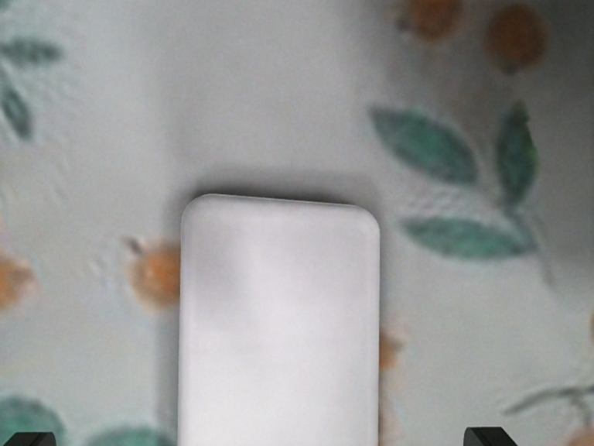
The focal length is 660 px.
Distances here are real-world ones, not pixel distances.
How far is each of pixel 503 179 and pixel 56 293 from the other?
165 mm

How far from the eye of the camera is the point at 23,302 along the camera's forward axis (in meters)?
0.236

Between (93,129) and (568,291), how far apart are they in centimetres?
18.0

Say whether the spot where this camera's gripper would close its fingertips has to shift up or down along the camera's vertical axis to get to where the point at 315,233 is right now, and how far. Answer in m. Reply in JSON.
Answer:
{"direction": "up", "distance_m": 0.049}

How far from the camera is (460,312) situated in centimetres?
24.3

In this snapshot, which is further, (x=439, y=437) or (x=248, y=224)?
(x=439, y=437)

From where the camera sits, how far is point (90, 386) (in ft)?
0.785

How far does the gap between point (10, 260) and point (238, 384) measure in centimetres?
9.2

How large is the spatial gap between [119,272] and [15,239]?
3.8 centimetres

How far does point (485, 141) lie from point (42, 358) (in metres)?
0.177

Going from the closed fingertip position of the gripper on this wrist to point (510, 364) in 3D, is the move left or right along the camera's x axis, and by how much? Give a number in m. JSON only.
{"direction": "right", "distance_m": 0.086}

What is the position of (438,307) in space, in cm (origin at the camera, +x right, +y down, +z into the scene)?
(5.2, 3.1, 24.2)

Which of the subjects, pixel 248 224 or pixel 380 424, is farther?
pixel 380 424

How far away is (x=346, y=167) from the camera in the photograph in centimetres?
23.6

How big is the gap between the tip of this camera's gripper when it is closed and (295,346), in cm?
7.8

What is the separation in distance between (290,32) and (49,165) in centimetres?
9.6

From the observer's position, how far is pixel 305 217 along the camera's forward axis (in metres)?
0.218

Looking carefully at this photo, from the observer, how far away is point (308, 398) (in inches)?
8.81

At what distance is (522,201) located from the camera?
0.240 m

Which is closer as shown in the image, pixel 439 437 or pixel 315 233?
pixel 315 233

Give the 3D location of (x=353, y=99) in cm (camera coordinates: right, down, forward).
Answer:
(2.0, -4.4, 23.4)

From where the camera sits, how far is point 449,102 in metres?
0.236

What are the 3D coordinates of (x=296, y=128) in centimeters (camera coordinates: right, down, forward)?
(0.0, -3.4, 23.4)

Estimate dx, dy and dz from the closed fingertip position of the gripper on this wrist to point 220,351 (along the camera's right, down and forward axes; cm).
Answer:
(-1.8, -0.9, 7.6)

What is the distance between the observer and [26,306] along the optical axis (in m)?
0.236
